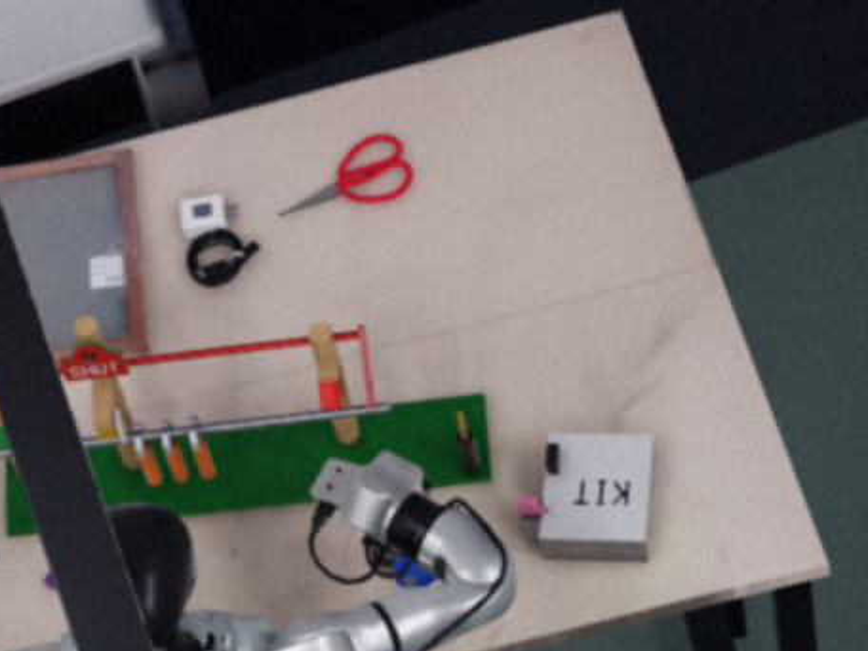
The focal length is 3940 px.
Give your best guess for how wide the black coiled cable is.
0.07 m
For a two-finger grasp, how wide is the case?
0.11 m
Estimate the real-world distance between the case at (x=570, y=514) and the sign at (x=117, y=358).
0.50 m
